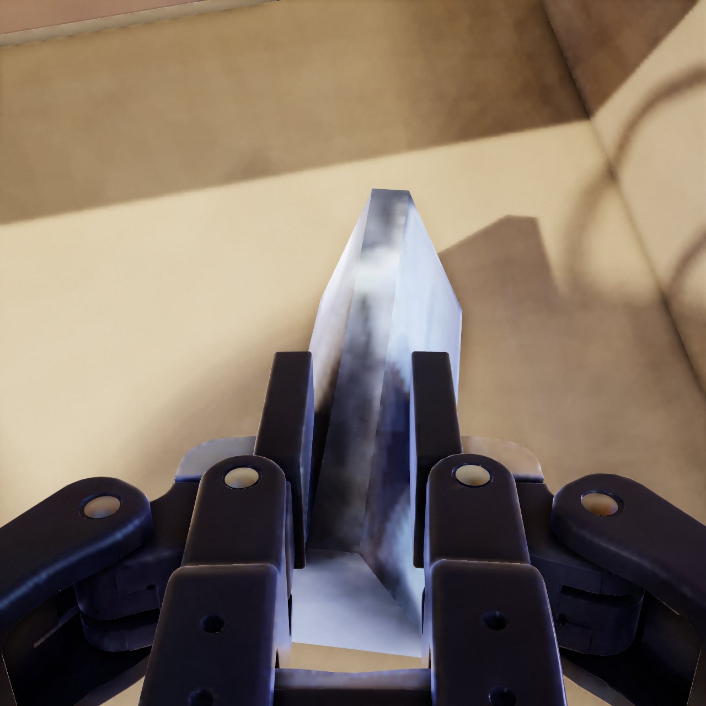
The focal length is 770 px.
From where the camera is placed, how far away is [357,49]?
0.837 feet

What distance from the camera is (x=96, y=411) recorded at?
0.678 feet

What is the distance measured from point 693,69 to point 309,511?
138 mm

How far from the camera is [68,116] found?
0.808 ft

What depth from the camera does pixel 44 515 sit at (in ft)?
0.324

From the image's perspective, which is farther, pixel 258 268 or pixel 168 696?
pixel 258 268

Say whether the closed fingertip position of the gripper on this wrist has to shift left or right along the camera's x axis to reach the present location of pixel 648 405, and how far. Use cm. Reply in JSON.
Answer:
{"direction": "right", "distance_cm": 7.8}

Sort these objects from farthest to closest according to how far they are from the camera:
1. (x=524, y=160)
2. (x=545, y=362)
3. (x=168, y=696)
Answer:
(x=524, y=160)
(x=545, y=362)
(x=168, y=696)

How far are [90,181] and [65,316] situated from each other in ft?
0.150

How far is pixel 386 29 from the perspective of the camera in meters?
0.259

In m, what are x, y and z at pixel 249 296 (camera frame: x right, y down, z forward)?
(-0.029, -0.016, 0.220)

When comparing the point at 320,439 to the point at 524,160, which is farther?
the point at 524,160

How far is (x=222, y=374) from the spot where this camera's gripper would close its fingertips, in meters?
0.070

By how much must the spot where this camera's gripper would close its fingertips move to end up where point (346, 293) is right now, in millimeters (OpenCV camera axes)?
(-2, -21, 14)

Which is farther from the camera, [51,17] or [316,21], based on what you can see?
[316,21]

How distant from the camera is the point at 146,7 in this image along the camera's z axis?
133 mm

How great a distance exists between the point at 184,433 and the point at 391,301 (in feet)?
0.257

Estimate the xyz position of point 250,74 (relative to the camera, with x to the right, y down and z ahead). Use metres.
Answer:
(-0.034, -0.091, 0.252)

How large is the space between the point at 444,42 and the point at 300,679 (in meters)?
0.226

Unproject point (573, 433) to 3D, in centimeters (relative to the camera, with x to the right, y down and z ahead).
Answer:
(5.8, 2.1, 20.2)

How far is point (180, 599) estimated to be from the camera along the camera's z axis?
0.080 meters

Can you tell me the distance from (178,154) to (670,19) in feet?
0.468

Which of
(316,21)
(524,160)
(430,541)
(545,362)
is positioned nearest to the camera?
(430,541)

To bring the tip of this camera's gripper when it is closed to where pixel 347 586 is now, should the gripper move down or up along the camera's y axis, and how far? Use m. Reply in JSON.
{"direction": "down", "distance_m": 0.030}

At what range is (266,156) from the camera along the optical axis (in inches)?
9.40

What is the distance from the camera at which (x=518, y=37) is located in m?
0.256

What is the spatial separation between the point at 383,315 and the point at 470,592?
8.0cm
